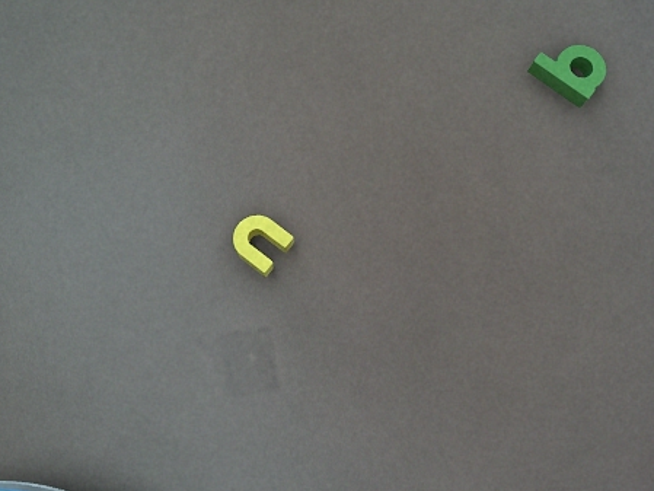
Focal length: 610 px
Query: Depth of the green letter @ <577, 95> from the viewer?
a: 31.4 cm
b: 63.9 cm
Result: a
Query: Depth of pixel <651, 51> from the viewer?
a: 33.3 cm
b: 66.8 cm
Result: a
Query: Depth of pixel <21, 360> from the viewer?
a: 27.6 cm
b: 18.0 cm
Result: a
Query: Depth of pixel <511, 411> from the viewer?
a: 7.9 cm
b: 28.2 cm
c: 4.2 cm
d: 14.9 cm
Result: b
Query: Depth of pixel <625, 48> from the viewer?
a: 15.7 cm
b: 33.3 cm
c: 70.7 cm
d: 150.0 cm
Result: b
